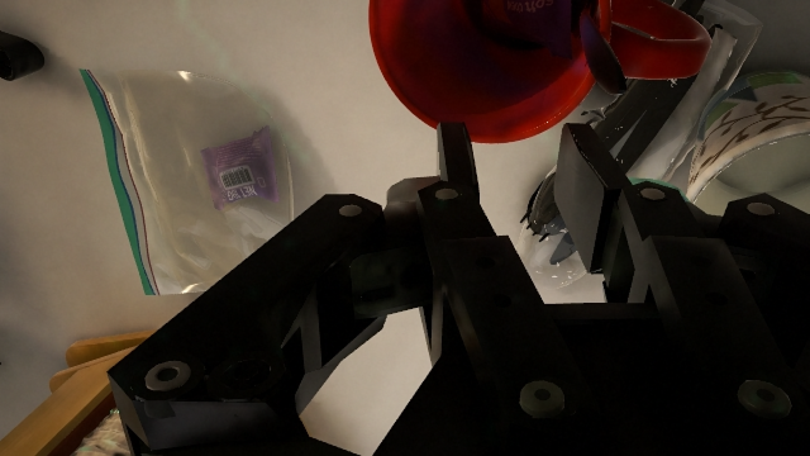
the clear zip bag at x=195, y=145 offset from the gripper tips along pointing direction - 22.8 centimeters
the clear zip bag at x=195, y=145 offset left or right of the fingertips - left: 15.5 centimeters
the spot at x=548, y=32 lateral position vs fingertips - right: 3.8 centimeters
range to the spot at x=548, y=32 - 28.5 centimeters
lateral correction for the spot at x=56, y=47 - left
the spot at x=490, y=113 depth estimate - 27.1 centimeters
